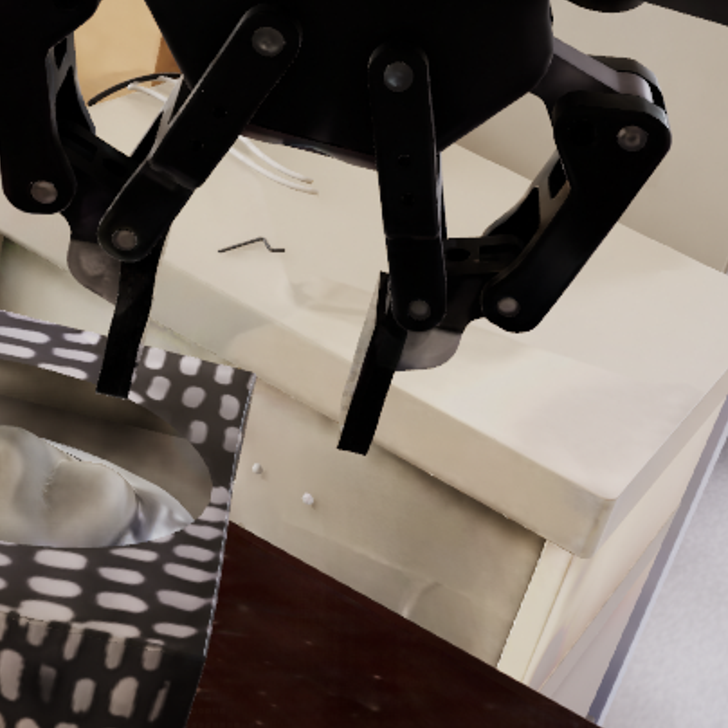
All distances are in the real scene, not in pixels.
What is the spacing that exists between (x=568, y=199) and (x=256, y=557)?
288 mm

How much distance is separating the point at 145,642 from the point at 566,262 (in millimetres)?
119

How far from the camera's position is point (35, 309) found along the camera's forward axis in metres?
1.04

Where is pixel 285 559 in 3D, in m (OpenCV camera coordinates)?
(-0.028, 0.070, 0.582)

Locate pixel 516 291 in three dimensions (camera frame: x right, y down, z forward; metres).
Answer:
(0.032, -0.015, 0.335)

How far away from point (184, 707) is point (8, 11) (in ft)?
0.49

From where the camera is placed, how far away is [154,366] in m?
0.43

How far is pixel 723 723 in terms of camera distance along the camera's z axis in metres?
1.80

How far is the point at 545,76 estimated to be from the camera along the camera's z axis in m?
0.32

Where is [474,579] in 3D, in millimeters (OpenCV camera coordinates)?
(66, 126, 941)

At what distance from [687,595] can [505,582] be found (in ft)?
3.66

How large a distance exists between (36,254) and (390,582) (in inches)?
12.04

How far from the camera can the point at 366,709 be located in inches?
20.80

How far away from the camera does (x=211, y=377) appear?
0.43 m

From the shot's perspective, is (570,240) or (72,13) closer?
(72,13)

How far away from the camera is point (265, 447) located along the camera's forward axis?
985 mm

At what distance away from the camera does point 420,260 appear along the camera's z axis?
33.1cm

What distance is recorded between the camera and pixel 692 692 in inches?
72.09
